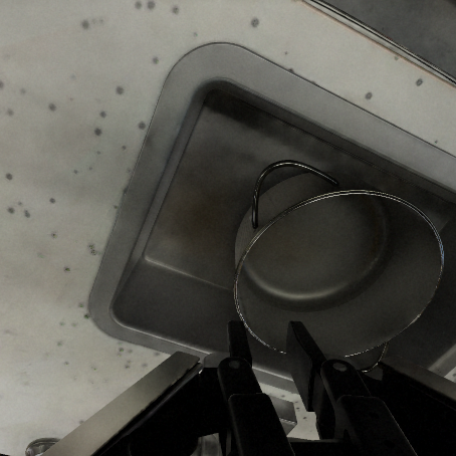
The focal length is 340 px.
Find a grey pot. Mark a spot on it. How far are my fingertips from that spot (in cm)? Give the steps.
Where the fingertips would meet: pixel (264, 338), depth ≈ 16.4 cm
Grey pot: pixel (372, 254), depth ≈ 27.2 cm
Ahead = object depth − fingertip depth = 27.2 − 16.4 = 10.8 cm
Right of the fingertips ≈ 10.6 cm
Down from the fingertips ≈ -3.6 cm
Distance = √(ahead² + right² + down²) = √(10.8² + 10.6² + (-3.6)²) = 15.6 cm
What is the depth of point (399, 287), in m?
0.245
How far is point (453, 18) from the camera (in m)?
0.621
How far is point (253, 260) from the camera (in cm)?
27.6
